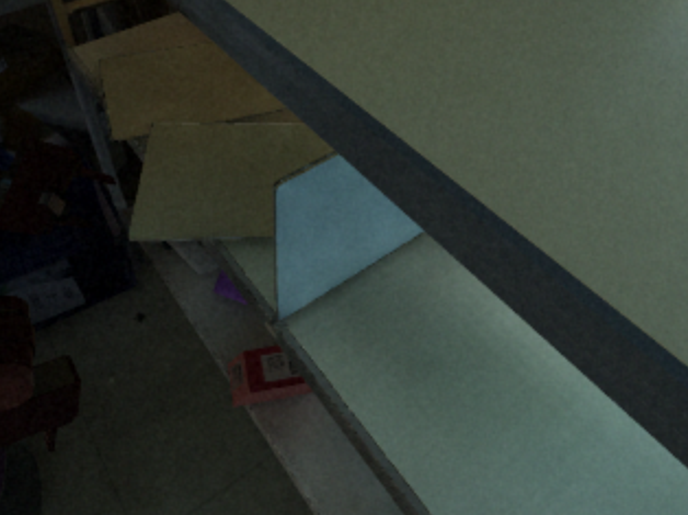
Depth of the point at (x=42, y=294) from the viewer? Looks like 1.60 m.
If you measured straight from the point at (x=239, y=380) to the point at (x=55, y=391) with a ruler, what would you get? Just about 0.73 m.
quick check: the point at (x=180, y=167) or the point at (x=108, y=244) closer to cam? The point at (x=180, y=167) is closer to the camera.
